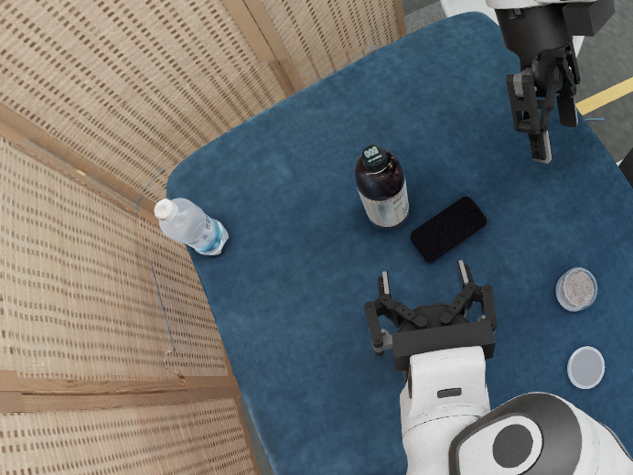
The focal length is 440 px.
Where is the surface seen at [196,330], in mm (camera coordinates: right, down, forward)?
(-345, 268, 1218)

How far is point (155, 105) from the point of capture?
0.872 m

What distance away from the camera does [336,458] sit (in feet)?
1.925

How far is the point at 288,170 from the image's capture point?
2.425ft

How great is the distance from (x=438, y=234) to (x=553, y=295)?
196 millimetres

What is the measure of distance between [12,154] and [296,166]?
0.536m

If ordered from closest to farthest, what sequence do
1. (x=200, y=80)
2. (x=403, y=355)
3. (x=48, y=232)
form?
1. (x=403, y=355)
2. (x=48, y=232)
3. (x=200, y=80)

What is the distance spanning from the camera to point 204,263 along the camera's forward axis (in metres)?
0.728

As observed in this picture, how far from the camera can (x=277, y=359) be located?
2.137 ft

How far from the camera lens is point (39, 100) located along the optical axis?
0.688m

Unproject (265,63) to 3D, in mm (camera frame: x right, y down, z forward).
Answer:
(-104, -388, 931)

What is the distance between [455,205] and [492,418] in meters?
0.391

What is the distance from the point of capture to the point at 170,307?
3.664 feet

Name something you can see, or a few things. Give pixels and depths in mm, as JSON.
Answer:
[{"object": "clear water bottle", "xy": [185, 224], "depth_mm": 601}, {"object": "dark brown bottle", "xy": [392, 197], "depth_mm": 546}, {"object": "black eraser", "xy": [431, 249], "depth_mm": 625}]

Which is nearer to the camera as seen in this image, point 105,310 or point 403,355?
point 403,355

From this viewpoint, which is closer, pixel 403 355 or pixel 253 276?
pixel 403 355

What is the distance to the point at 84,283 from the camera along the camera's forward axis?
2.627 feet

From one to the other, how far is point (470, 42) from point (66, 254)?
2.847 ft
